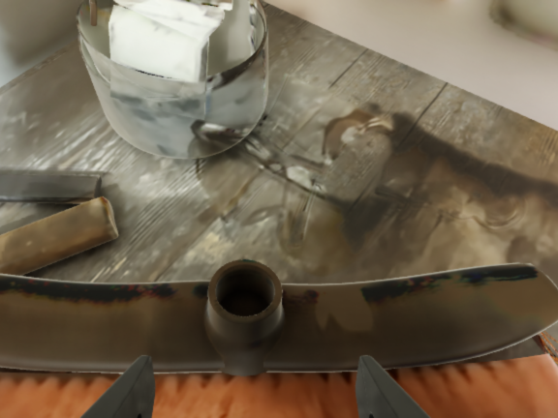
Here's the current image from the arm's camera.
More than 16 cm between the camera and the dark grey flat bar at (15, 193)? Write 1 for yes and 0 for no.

1

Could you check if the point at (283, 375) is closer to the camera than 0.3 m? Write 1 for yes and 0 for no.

1

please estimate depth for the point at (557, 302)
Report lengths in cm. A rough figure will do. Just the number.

22

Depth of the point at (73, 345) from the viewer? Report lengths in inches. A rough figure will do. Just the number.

8

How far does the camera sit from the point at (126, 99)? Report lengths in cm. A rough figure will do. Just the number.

32

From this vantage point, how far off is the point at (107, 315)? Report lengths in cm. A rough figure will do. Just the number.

21

